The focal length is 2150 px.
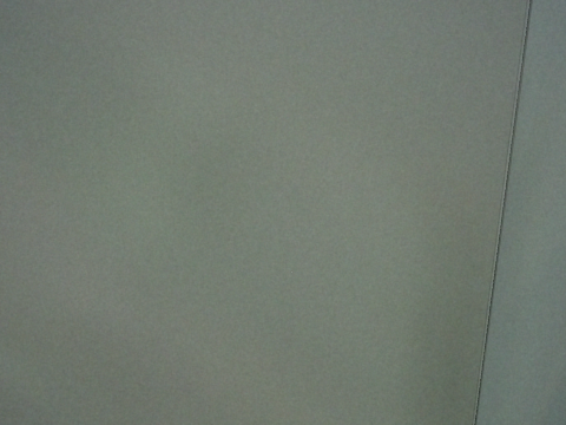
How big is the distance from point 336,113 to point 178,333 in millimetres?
330

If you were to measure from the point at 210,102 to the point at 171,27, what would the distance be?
6.2cm

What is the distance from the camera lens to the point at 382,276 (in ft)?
4.98

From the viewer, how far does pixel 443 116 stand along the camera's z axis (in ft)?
4.53

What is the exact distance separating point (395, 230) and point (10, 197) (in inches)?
14.60

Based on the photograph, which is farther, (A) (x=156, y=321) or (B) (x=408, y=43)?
(A) (x=156, y=321)

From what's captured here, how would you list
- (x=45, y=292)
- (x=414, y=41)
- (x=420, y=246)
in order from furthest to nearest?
1. (x=45, y=292)
2. (x=420, y=246)
3. (x=414, y=41)

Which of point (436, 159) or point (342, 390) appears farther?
point (342, 390)

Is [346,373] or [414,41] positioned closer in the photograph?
[414,41]

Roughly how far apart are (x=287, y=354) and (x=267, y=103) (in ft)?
0.82

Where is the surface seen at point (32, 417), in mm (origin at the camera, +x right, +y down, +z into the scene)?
(-222, 181, 1900)

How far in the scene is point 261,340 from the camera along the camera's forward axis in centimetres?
164.4

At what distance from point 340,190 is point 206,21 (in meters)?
0.15

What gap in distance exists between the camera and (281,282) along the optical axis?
1.58 m

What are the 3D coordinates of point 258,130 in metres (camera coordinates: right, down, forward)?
(-0.017, -0.057, 1.489)

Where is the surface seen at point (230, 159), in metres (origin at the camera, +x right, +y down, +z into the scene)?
(-0.037, -0.037, 1.526)

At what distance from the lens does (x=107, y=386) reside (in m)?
1.80

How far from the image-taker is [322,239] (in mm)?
1527

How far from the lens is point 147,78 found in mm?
1518

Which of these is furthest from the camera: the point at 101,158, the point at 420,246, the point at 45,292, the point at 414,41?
the point at 45,292

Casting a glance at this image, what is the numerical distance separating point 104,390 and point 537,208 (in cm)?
48.5

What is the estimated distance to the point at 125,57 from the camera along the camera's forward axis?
151.7 cm

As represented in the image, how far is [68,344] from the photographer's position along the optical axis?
5.882ft
